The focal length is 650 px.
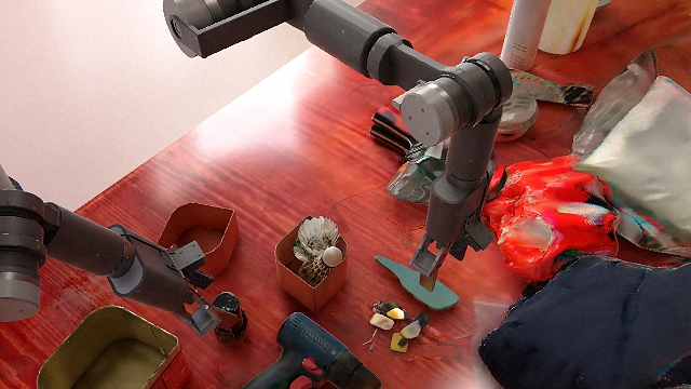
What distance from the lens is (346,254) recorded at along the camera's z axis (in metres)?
0.944

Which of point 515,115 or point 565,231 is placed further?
point 515,115

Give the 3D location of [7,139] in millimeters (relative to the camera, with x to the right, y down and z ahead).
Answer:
(-1176, -189, 2255)

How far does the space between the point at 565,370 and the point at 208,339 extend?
485 mm

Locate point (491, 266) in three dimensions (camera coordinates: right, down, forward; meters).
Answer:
(0.228, 0.112, 1.013)

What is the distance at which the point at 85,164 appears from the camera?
2184 mm

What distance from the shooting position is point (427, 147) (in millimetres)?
1099

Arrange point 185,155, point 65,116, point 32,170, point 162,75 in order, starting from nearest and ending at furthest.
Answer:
1. point 185,155
2. point 32,170
3. point 65,116
4. point 162,75

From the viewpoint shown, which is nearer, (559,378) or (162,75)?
(559,378)

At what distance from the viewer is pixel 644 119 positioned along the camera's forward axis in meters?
1.150

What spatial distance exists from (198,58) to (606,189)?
6.165 ft

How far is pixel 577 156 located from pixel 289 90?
0.549 metres

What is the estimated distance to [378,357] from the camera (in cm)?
91.3

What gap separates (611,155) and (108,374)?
85.5 centimetres

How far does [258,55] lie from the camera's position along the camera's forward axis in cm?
256.6

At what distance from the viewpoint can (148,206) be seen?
1083mm

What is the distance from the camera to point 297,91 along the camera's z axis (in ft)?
4.177
